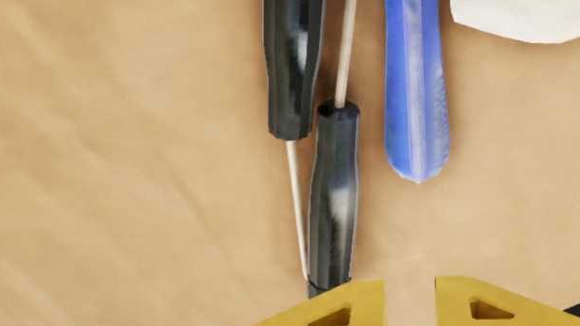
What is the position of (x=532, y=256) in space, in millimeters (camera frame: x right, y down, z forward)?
(48, 18, 144)

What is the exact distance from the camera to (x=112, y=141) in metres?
0.138

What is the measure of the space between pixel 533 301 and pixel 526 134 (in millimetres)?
51

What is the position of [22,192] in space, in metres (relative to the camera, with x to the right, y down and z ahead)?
(-0.048, 0.006, 0.148)

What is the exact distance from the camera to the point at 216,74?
12.7cm

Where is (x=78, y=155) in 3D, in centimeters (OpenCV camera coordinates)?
(-3.6, -0.1, 14.1)

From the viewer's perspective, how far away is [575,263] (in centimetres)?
14.4

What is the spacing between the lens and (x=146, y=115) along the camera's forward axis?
0.134 metres

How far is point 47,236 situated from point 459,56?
0.087 meters

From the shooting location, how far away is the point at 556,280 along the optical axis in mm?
147

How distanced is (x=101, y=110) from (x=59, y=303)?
5.3cm

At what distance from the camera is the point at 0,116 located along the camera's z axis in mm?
138

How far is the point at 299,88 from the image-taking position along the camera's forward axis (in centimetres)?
11.7

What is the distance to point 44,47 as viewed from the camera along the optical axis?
0.128 metres

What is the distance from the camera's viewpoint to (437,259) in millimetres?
147
